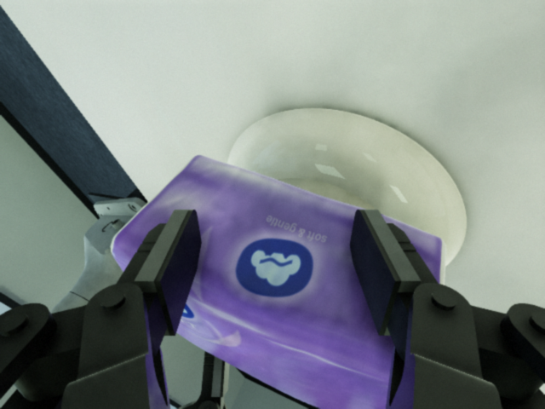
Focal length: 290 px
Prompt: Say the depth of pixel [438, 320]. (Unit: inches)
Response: 2.4 inches

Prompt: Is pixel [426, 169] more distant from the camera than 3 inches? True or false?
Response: True

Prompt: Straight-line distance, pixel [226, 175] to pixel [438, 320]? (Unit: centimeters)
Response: 10.1 centimeters

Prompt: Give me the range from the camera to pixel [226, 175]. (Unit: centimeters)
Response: 13.6 centimeters

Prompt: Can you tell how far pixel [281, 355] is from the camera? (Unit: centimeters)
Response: 11.0 centimeters

